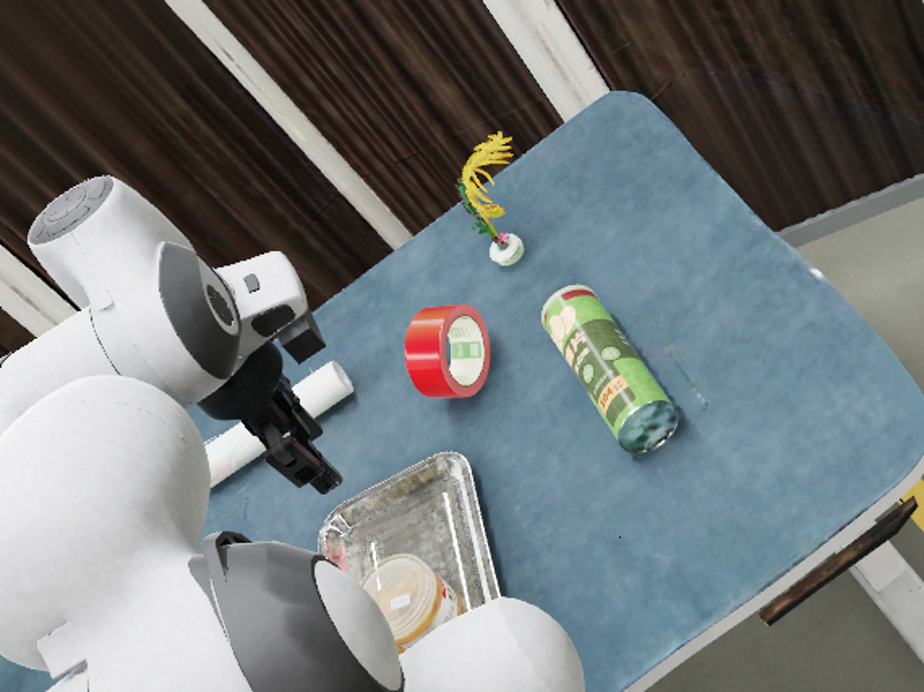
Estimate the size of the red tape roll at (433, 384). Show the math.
True size ≈ 9.8 cm
Edge pixels: (447, 306), (447, 396)
Size in pixels = 396 − 306 = 90 px
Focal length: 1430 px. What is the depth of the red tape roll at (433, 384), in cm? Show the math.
Depth = focal length × true size ÷ size in pixels = 1430 × 9.8 ÷ 90 = 155.7 cm
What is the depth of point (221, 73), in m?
2.073
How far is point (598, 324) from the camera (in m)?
1.496
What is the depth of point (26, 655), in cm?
63.4
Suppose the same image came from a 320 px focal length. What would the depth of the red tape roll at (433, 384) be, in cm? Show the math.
Depth = focal length × true size ÷ size in pixels = 320 × 9.8 ÷ 90 = 34.8 cm
